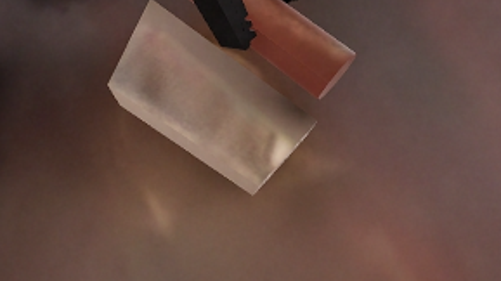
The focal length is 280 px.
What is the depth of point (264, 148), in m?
0.111
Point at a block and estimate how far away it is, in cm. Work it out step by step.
Location: (179, 71)
Opposite edges: (126, 45), (284, 160)
Apparent span = √((284 − 126)² + (160 − 45)²) = 195 px
True span ≈ 8.4 cm
Distance from the camera = focal length × true span ÷ apparent span = 280 × 8.4 ÷ 195 = 12.1 cm
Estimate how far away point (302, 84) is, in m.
0.108
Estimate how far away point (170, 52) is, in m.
0.123
